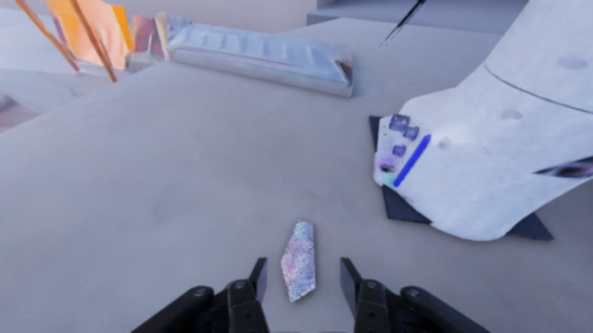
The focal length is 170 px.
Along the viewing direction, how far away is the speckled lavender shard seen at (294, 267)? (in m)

It's about 0.168 m away.

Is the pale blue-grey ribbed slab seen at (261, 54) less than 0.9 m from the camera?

Yes.

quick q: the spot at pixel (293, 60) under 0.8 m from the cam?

Yes.

